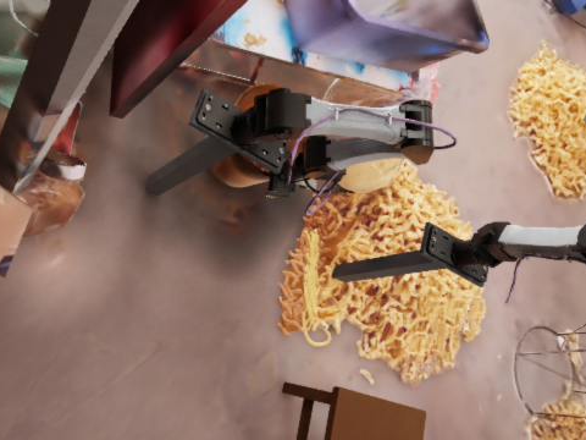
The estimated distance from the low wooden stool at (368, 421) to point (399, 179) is 0.83 m.
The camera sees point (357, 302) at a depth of 1.87 m.
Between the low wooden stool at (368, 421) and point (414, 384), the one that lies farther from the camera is point (414, 384).
